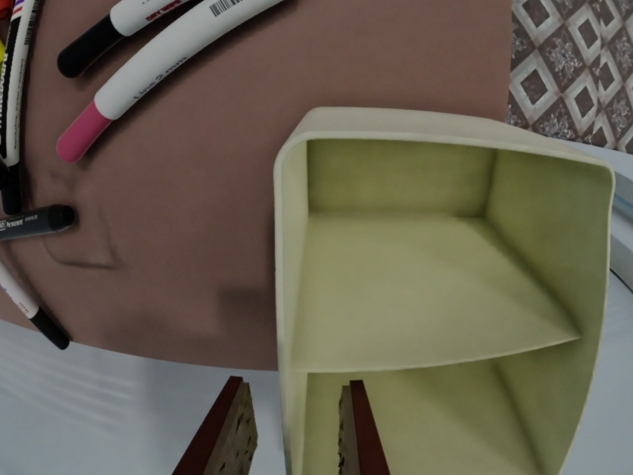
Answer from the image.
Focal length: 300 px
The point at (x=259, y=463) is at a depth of 6.7 inches.
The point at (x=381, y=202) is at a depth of 5.0 inches.
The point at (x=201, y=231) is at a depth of 5.5 inches.
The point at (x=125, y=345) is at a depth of 7.5 inches.
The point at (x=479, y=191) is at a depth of 4.9 inches.
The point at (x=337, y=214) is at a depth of 5.2 inches.
